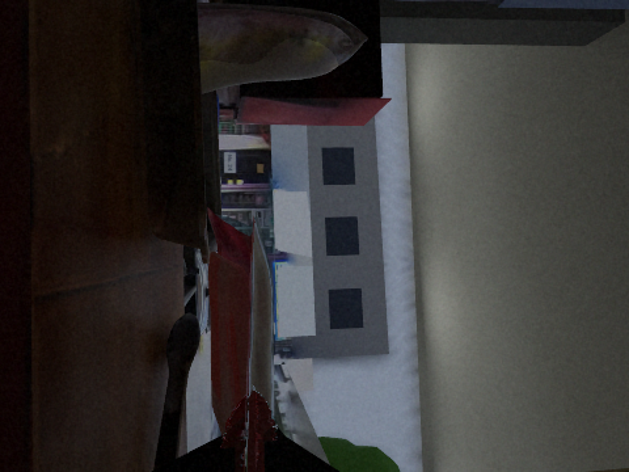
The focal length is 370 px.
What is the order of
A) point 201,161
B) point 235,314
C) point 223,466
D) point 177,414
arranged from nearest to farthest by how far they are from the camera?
point 223,466, point 235,314, point 201,161, point 177,414

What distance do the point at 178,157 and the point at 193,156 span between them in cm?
1.4

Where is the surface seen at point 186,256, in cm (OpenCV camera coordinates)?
(-38.3, 6.0, 107.1)

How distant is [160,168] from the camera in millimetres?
326

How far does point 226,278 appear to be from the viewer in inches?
8.52

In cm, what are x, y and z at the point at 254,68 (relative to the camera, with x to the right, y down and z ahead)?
(-7.3, -20.2, 44.1)

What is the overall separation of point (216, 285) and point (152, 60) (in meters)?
0.224

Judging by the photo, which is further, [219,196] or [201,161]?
[219,196]

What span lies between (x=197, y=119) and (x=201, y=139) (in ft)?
0.055

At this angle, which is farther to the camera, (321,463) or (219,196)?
(219,196)

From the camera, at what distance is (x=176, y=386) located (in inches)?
14.38

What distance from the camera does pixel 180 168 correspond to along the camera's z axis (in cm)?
32.4

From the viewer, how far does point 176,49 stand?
31.8cm

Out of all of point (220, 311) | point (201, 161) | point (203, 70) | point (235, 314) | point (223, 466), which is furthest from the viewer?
point (203, 70)

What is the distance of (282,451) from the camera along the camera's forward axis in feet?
0.359

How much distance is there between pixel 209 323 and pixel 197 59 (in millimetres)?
1336

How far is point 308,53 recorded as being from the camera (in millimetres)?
423

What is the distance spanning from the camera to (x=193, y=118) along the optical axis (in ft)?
1.050

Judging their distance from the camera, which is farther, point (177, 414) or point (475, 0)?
point (475, 0)

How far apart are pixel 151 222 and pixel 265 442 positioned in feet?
0.874

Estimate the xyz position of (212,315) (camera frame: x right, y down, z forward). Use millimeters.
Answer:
(-72, 56, 255)

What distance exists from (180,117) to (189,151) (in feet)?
0.104

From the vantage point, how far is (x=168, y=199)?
0.327 m
